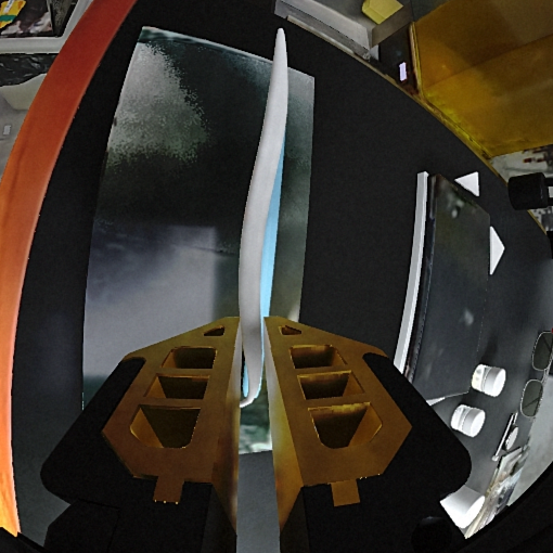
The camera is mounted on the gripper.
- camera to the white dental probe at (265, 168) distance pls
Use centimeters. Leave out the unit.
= 9.1
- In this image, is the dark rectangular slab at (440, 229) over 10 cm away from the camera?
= yep
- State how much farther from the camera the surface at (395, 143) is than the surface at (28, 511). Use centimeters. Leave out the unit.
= 9.2
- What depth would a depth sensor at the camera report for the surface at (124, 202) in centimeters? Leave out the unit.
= 11.0
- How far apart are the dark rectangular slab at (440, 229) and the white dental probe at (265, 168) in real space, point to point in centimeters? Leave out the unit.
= 14.1
